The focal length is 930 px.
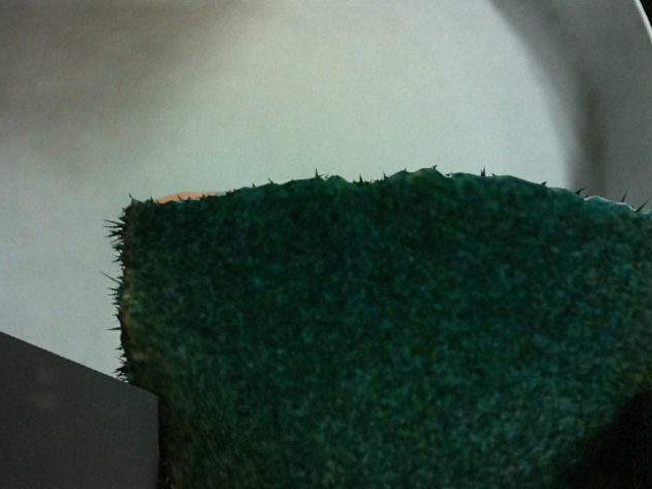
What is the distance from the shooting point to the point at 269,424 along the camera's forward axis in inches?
3.42

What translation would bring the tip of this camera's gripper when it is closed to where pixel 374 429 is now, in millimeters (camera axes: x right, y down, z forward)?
(-1, -5, -19)

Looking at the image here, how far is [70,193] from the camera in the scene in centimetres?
20.8

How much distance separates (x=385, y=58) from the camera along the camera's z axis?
221 millimetres

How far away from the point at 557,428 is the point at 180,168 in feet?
0.459

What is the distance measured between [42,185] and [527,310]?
0.482 feet

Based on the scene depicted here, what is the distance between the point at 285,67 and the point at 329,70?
0.034 ft

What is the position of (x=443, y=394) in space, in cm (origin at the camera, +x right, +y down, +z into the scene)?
(1.1, 1.4, 8.7)

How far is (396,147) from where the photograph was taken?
0.701 ft

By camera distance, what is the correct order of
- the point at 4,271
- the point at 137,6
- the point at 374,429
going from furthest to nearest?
the point at 137,6, the point at 4,271, the point at 374,429

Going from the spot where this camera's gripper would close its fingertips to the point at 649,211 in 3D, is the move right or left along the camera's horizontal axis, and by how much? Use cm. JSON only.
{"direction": "right", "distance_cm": 2.6}

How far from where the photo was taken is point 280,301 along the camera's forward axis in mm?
90

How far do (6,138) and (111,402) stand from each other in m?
0.156

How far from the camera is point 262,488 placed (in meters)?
0.086

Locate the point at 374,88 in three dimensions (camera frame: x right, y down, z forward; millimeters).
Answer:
(11, -37, 218)

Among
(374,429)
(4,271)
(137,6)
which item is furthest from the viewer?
(137,6)

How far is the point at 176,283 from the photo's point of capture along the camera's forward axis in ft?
0.300

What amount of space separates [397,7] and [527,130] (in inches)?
1.70

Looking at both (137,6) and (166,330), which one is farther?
(137,6)

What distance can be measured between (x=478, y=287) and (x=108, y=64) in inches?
5.99

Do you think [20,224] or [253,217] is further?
[20,224]

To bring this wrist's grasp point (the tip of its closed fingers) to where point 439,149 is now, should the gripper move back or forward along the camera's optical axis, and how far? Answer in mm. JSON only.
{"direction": "forward", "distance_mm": 109}

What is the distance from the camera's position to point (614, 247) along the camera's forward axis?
0.294 feet

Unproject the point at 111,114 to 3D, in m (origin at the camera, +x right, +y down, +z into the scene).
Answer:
(-0.049, -0.030, 0.214)

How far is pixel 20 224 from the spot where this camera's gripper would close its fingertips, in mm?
127

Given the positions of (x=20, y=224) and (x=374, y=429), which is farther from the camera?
(x=20, y=224)

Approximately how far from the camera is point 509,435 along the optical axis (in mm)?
86
